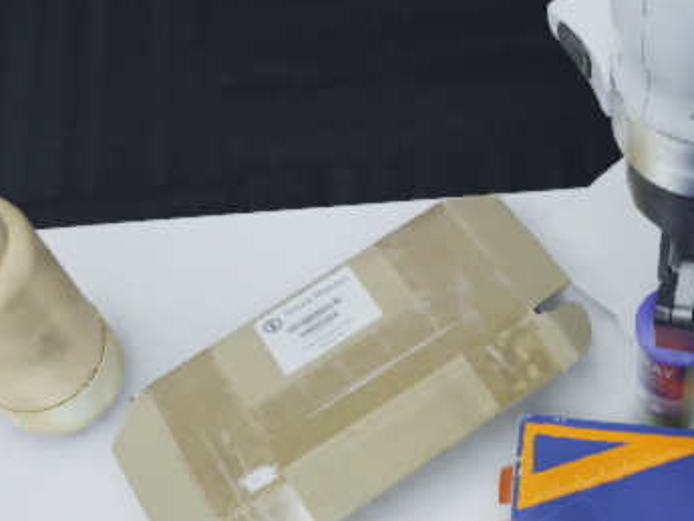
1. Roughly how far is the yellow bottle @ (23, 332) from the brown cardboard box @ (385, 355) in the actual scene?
about 23.0 cm
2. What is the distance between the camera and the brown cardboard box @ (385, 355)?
about 97.8 cm
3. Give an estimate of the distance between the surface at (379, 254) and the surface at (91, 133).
about 109.0 cm
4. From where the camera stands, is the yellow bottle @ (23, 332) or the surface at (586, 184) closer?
the yellow bottle @ (23, 332)
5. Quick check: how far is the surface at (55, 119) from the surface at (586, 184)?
about 73.2 cm
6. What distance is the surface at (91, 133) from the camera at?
about 203.5 cm
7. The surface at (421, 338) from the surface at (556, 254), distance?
about 13.9 cm
